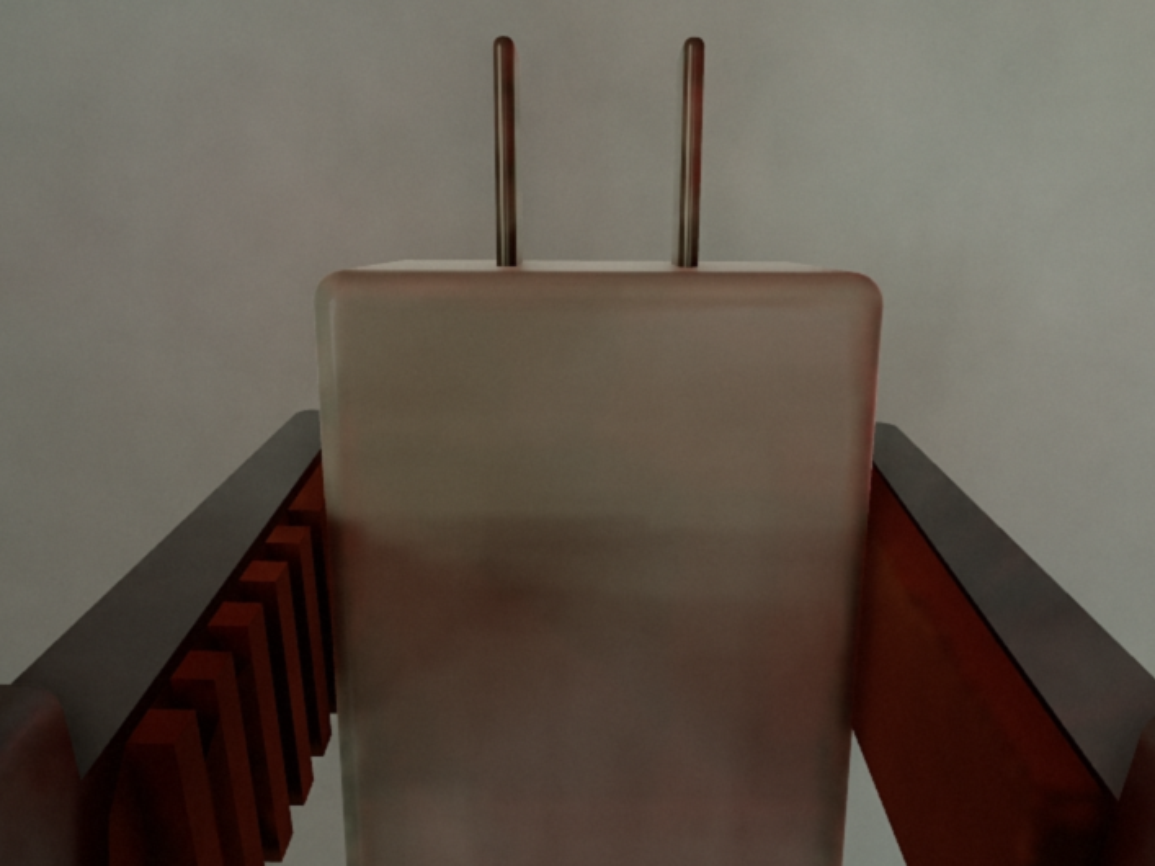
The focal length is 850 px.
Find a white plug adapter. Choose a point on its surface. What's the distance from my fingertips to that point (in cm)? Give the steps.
Where the fingertips would meet: pixel (594, 503), depth ≈ 7.2 cm
White plug adapter: pixel (615, 505), depth ≈ 5.4 cm
Forward = object depth - fingertip depth = 5.4 - 7.2 = -1.8 cm
Right of the fingertips ≈ 0.1 cm
Down from the fingertips ≈ -0.2 cm
Distance = √(forward² + right² + down²) = √((-1.8)² + 0.1² + (-0.2)²) = 1.8 cm
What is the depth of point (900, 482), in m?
0.060
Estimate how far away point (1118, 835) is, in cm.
3.4
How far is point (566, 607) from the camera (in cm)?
5.5
